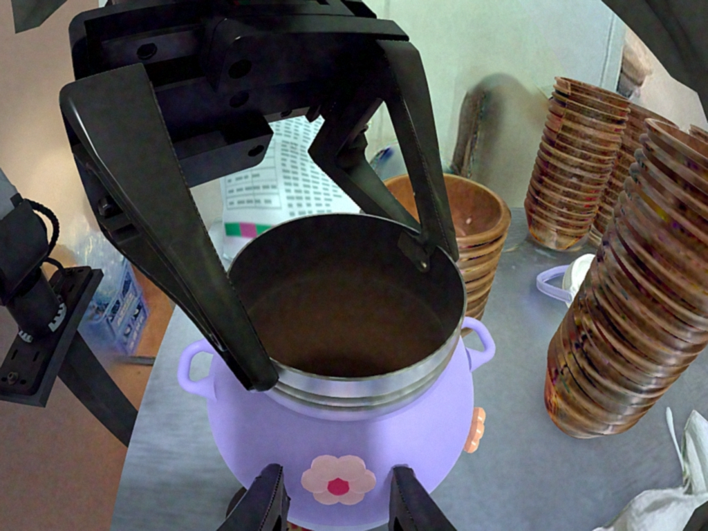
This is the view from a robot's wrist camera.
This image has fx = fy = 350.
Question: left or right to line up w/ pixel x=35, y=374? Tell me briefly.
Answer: Going by the photo, left.

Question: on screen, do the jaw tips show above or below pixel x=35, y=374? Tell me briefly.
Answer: In the picture, the jaw tips are below pixel x=35, y=374.

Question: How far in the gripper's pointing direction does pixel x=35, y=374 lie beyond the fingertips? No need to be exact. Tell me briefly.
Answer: I'd say 0.14 metres.

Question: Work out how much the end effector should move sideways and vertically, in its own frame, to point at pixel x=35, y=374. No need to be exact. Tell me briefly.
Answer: It's 0.32 metres left and 0.10 metres down.

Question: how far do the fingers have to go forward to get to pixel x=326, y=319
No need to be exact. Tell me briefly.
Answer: Roughly 0.10 metres ahead of the tips.

